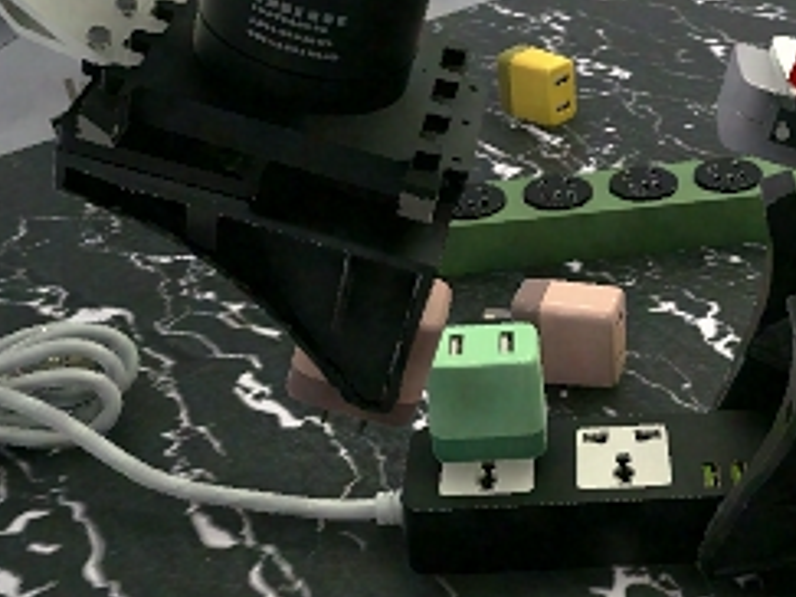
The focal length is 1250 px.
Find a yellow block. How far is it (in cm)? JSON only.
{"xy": [525, 80], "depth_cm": 77.3}
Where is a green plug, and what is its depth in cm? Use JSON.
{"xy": [502, 421], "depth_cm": 44.4}
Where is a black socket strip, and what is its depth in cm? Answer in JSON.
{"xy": [643, 493], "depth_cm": 43.7}
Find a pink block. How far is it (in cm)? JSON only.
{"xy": [568, 323], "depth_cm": 52.5}
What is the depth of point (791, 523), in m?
0.427
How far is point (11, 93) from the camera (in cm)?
80.2
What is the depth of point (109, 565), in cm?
46.3
